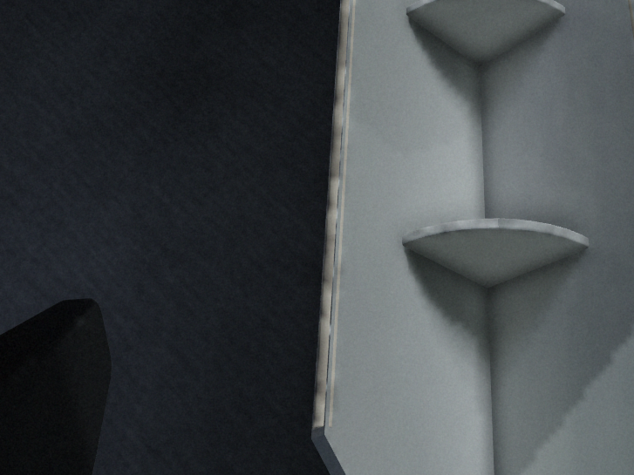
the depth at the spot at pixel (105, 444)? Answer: About 17 cm
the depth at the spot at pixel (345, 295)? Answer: About 11 cm
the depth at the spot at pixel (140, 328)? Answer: About 18 cm
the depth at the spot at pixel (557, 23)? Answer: About 14 cm
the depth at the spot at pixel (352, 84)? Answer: About 13 cm
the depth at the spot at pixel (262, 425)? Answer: About 17 cm
